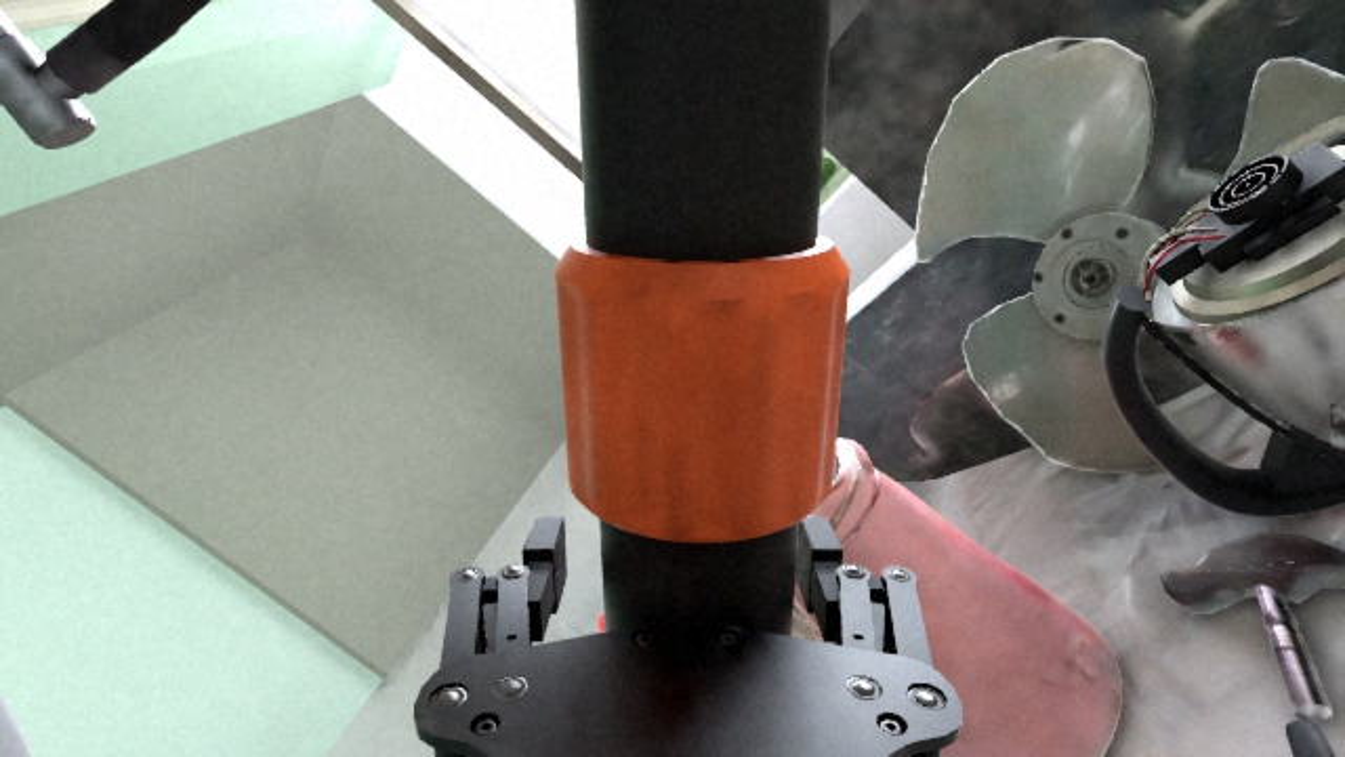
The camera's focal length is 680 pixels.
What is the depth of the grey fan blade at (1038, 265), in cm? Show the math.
Physical size ≈ 36.8 cm
Opposite edges: (1032, 443), (1047, 40)
Apparent size = √((1047 − 1032)² + (443 − 40)²) = 403 px
Depth = focal length × physical size / apparent size = 680 × 36.8 / 403 = 62.1 cm
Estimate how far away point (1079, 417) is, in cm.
62.4
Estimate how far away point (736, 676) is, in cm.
11.8
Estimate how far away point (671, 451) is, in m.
0.116
